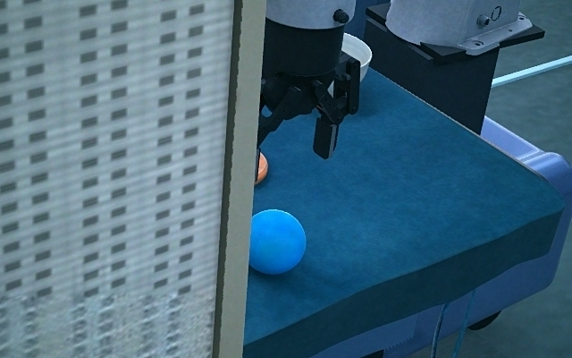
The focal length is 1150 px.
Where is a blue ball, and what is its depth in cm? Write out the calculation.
Location: (276, 255)
Edges: (275, 274), (280, 210)
Span in pixels = sqrt((280 - 275)^2 + (274 - 210)^2) = 64 px
Physical span: about 6.3 cm
Depth = focal length * physical span / span in pixels = 1150 * 6.3 / 64 = 113.2 cm
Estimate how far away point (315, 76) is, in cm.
104.8
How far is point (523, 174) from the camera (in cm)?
134.9
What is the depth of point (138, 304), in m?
0.869
